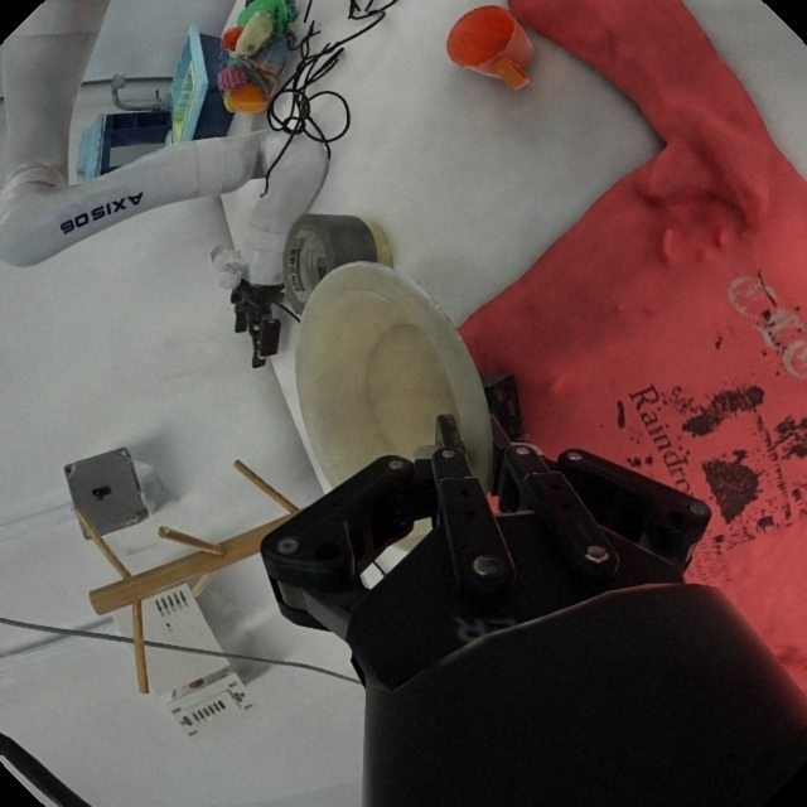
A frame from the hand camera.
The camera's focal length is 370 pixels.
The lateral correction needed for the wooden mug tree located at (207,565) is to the left.
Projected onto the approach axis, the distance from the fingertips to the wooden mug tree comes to 53 mm.
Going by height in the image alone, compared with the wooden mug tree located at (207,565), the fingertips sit higher.
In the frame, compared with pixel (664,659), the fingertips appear higher.
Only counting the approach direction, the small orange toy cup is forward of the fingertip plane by 118 mm.
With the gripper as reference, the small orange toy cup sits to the right.
